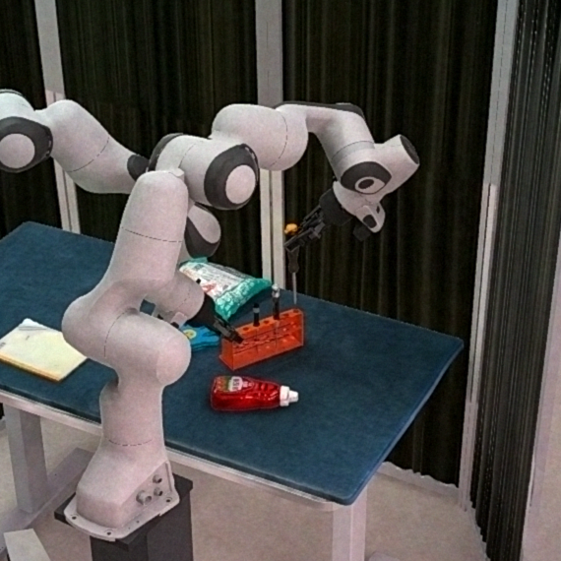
The z-distance from the camera to the white notepad @ column 43, row 356 is 2.88 m.
Between the red ketchup bottle @ column 231, row 393 and the surface at column 124, row 342, the greater distance from the camera belongs to the red ketchup bottle @ column 231, row 393.
The actual distance between the red ketchup bottle @ column 231, row 393 and the white notepad @ column 43, row 356 is close to 0.46 m.
When the orange holder @ column 295, row 320 and the surface at column 215, row 123 are compared by camera distance, the farther is the orange holder @ column 295, row 320.
By my estimate, the surface at column 397, row 185 is 2.66 m from the camera.
